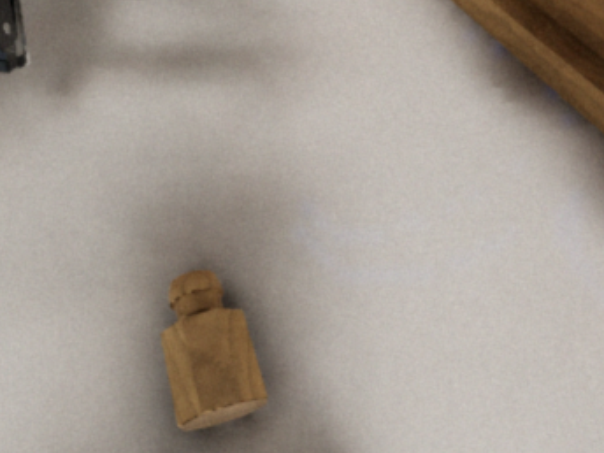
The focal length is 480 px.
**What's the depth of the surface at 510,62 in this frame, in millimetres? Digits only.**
195

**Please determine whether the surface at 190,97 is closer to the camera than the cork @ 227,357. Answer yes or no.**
No

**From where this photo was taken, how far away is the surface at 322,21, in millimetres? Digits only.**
200

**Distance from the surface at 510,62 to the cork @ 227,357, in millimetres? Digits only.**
163

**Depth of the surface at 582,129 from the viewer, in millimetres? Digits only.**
180

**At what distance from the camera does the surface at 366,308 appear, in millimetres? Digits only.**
140

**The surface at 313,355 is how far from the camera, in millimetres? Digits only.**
133

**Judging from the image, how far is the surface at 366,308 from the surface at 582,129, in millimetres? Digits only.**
109

